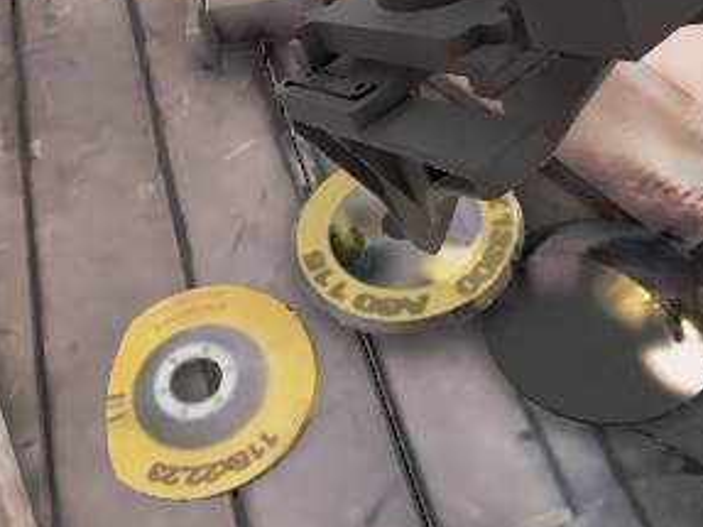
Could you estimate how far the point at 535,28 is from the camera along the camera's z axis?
15.7 cm

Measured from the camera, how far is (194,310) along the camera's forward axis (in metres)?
0.400

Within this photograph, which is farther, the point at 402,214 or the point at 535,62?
the point at 402,214

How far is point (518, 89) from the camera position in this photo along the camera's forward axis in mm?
309

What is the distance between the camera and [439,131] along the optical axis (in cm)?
21.6

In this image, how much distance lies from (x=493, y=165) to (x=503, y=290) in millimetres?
192

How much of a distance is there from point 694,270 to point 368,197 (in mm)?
151

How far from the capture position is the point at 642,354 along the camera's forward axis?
35.5 cm

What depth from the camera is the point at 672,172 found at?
34.9 centimetres

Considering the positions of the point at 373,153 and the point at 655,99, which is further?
the point at 655,99

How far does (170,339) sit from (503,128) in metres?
0.233

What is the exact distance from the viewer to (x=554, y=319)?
369 millimetres

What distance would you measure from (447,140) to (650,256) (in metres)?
0.206

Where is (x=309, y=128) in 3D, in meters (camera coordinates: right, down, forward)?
(-0.013, -0.044, 0.278)

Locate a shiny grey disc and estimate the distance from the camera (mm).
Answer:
(652,341), 357 mm

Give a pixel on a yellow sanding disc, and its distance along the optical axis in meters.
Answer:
(251, 439), 0.358 meters

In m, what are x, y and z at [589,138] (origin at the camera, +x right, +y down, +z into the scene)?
(0.106, -0.056, 0.376)

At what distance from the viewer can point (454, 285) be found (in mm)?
373

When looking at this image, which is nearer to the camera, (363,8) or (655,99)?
(363,8)
